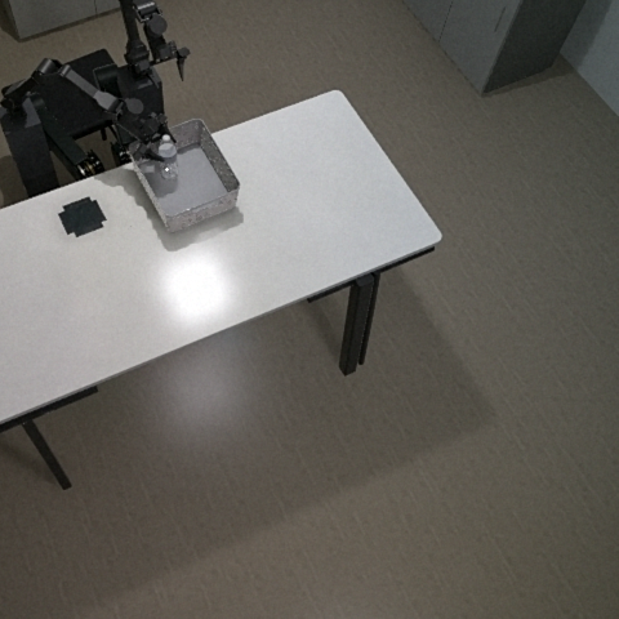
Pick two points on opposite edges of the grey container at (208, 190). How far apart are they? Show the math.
Physical span ≈ 30.1 cm
Edge pixels: (146, 190), (225, 157)
Apparent span = sqrt((225 - 146)^2 + (190 - 157)^2) = 86 px
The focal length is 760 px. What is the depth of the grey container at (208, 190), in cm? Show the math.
Distance from the camera = focal length * physical span / apparent span = 760 * 30.1 / 86 = 266.0 cm
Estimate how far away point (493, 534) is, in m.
2.972
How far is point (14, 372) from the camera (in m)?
2.429
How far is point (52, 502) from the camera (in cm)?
304.9
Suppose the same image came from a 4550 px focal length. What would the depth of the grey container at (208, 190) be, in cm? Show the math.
Distance from the camera = focal length * physical span / apparent span = 4550 * 30.1 / 86 = 1592.5 cm
